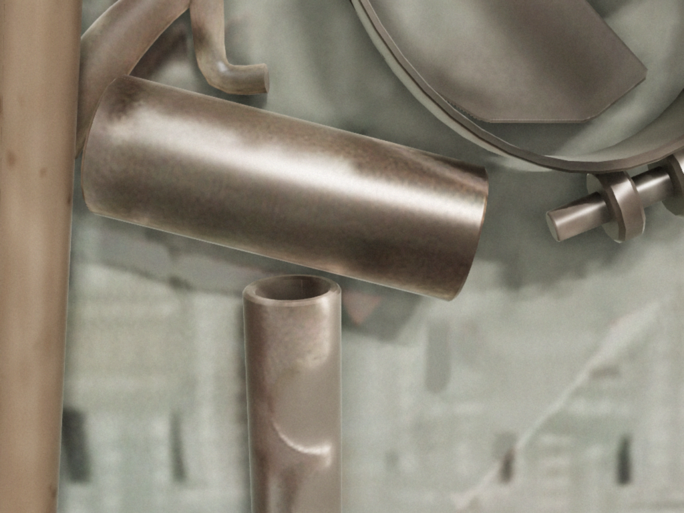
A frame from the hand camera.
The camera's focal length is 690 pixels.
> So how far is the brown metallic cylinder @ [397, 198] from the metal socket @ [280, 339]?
4.9cm.
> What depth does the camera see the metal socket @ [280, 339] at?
18.6cm.
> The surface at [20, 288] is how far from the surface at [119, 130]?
4.8cm.
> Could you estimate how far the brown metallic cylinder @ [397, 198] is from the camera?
17.2cm.
